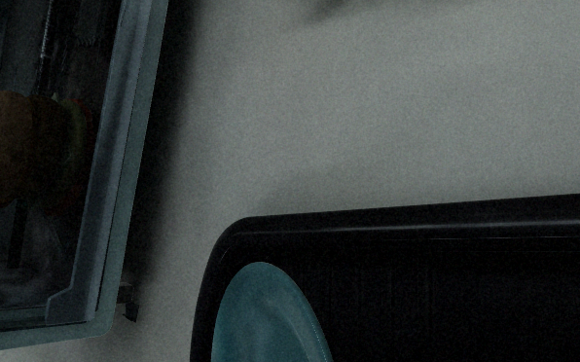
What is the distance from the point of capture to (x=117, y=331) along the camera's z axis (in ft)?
1.150

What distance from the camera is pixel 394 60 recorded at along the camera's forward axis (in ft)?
0.670

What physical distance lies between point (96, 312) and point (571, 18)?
305 mm

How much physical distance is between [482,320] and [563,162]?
67 mm

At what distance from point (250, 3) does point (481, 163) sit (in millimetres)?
190

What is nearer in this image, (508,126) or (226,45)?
(508,126)

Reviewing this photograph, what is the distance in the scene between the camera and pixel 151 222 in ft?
1.103

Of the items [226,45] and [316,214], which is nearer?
[316,214]

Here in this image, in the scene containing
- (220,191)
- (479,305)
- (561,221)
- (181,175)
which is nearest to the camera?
(561,221)

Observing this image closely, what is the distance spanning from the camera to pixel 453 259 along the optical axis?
168mm

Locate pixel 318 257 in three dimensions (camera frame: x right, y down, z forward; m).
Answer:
(0.015, 0.040, 0.218)

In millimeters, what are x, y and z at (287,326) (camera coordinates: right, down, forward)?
(0, 46, 133)

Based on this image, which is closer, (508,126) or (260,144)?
(508,126)

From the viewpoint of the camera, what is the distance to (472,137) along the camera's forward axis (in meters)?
0.172

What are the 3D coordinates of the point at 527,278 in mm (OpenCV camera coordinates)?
(88, 36, 148)

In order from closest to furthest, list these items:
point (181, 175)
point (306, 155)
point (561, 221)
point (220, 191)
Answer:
point (561, 221)
point (306, 155)
point (220, 191)
point (181, 175)

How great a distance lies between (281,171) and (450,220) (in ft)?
0.397

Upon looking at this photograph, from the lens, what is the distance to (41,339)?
267mm

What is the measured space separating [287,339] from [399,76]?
0.432 feet

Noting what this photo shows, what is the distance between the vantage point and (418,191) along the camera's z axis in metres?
0.185

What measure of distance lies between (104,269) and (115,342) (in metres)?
0.097

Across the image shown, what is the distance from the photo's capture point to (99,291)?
289mm

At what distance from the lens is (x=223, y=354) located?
0.168 m
